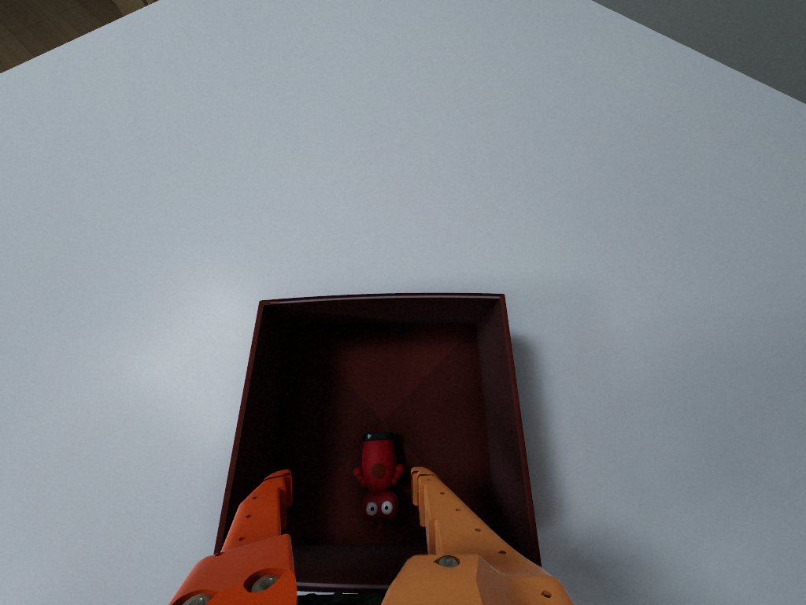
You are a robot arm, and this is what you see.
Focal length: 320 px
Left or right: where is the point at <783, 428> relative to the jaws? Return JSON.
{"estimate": "right"}

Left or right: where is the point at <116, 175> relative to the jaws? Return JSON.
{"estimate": "left"}

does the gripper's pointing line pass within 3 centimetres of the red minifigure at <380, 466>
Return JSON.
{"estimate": true}

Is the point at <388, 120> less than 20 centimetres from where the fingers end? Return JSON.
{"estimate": false}

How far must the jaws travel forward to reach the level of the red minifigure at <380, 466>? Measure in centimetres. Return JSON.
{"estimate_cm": 3.1}

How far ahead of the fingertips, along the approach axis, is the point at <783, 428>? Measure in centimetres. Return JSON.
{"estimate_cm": 5.5}

